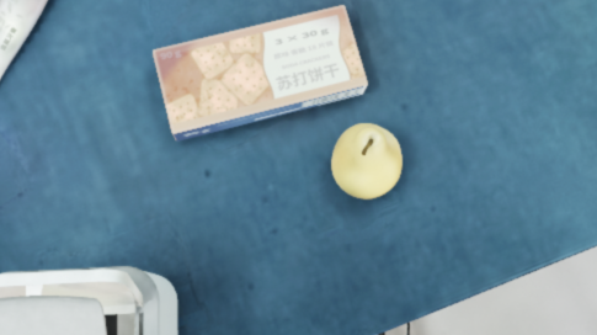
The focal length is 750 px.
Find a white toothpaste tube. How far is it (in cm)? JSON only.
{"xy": [6, 26], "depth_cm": 76.1}
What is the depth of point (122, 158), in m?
0.762
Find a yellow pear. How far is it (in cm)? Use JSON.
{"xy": [363, 158], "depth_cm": 70.4}
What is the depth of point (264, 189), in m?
0.770
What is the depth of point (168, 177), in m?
0.762
